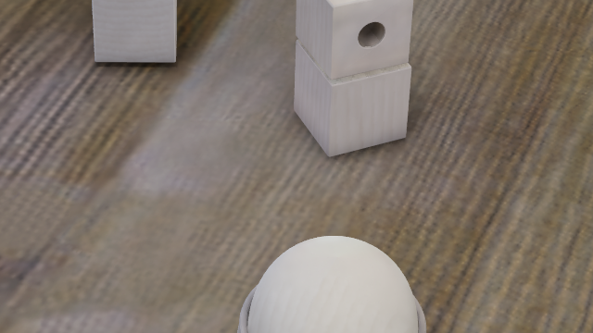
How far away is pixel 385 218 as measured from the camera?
0.557 m

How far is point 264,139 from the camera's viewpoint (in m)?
0.588

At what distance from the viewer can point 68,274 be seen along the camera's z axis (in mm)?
531

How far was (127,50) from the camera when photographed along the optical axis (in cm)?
61.4

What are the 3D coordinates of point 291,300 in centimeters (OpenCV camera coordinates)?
(-0.1, 3.3, 41.6)

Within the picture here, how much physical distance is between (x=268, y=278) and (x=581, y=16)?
0.886ft

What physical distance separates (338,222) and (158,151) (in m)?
0.070

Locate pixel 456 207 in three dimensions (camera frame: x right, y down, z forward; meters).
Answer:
(0.052, 0.014, 0.562)

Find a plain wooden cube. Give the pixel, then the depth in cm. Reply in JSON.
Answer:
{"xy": [353, 112], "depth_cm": 57.2}

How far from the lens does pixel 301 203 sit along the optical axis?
1.841 feet

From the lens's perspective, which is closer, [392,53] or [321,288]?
[321,288]

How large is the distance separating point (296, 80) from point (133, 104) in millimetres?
59

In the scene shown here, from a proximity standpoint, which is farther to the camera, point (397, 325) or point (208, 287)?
point (208, 287)

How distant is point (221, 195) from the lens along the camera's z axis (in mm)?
563

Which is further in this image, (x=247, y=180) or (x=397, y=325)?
(x=247, y=180)

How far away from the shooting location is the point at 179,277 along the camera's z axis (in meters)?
0.531

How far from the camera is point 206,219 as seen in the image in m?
0.553

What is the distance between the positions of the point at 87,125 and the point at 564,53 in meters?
0.179
